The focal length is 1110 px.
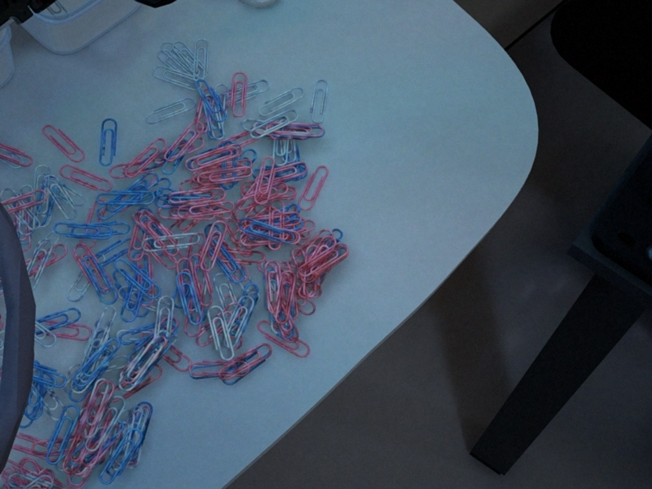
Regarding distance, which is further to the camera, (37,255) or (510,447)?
(510,447)

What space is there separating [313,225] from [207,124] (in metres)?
0.086

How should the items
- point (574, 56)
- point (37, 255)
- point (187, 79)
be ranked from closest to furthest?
1. point (37, 255)
2. point (187, 79)
3. point (574, 56)

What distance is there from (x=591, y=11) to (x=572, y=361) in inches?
11.79

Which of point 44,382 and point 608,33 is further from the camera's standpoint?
point 608,33

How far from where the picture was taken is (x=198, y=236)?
0.595m

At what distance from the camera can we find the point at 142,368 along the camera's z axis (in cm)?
55.6

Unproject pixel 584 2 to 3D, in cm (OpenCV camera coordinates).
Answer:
(22.0, -20.7, 95.1)

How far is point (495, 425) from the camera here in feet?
3.519

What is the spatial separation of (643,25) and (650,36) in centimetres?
1.2

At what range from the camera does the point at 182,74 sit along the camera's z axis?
2.120ft

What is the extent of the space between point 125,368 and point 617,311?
386mm

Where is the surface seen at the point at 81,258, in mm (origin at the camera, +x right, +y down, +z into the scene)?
(-129, 7, 586)

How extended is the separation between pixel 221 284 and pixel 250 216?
0.044 meters

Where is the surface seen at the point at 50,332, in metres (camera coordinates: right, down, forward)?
(-0.140, 0.044, 0.566)

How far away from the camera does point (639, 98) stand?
0.906 m

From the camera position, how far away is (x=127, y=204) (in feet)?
1.963

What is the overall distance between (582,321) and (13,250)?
606 millimetres

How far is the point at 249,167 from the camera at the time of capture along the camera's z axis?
0.617 metres

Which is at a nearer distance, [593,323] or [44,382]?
[44,382]

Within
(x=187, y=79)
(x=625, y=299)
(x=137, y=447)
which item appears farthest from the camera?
(x=625, y=299)

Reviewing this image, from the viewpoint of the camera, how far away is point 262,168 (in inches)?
24.61

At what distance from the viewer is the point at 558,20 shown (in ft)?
3.092
